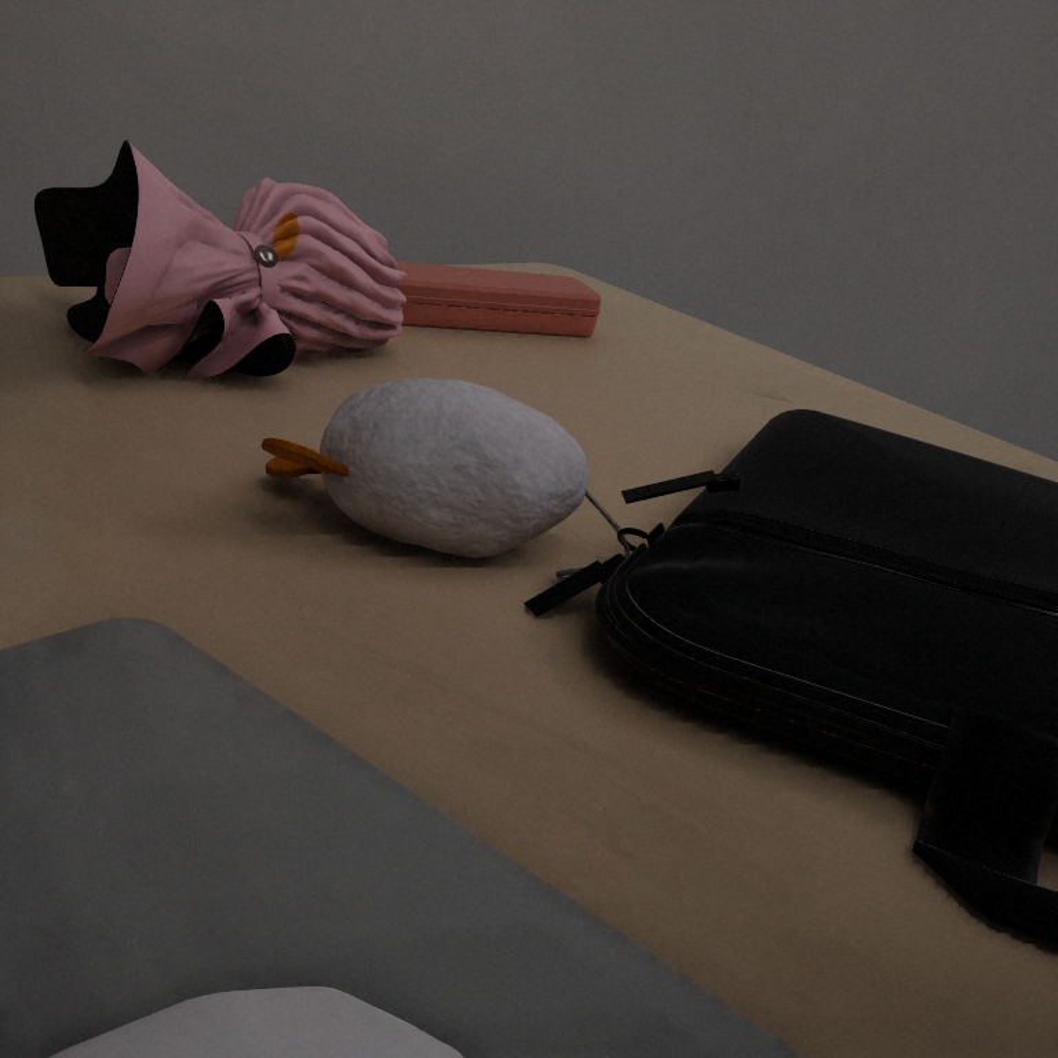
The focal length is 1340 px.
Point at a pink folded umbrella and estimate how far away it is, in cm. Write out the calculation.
Pixel: (115, 227)
Edge pixels: (40, 231), (402, 322)
Size in pixels = √((402 - 40)² + (322 - 231)²) = 373 px
Physical size ≈ 18.2 cm
Distance = focal length × physical size / size in pixels = 1340 × 18.2 / 373 = 65.4 cm
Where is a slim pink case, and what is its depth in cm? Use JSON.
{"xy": [460, 318], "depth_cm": 75.9}
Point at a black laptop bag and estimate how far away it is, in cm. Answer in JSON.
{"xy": [814, 566], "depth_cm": 45.6}
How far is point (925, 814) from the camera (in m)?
0.368
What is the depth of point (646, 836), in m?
0.343
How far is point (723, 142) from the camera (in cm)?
115.9
